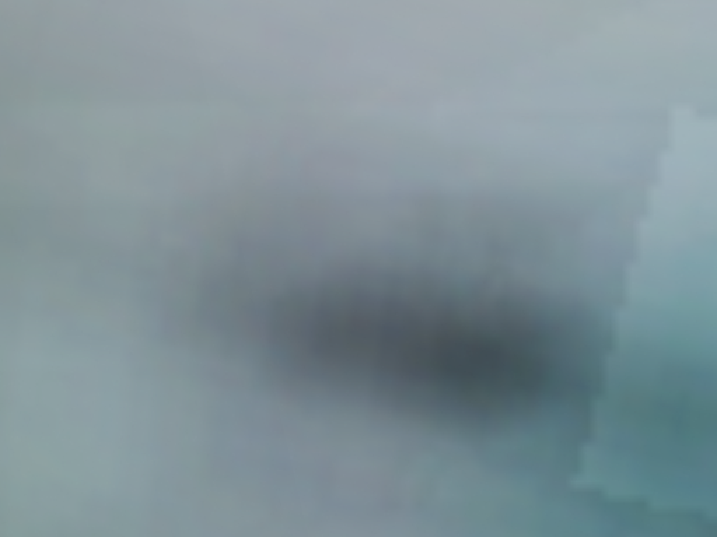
Less than 22 centimeters between the lens and the spot at (614,285)? Answer yes or no.
no
Say the depth of the spot at (21,388). Give it in centimetres.
approx. 53.4 centimeters
How far does the camera sit from the spot at (6,143) in centimetres?
approx. 51.3 centimeters
How far away does the spot at (531,197) sit from the point where this was shot in centimetres?
approx. 49.6 centimeters
Determine whether the spot at (363,55) is located at a distance greater than 30 centimeters from the camera. Answer yes or no.
yes
Find the depth of the spot at (510,186). Give it in centimetres.
approx. 49.6 centimeters
Between the spot at (21,388) and the spot at (531,197), how far is it in centimetres?
approx. 8.8 centimeters
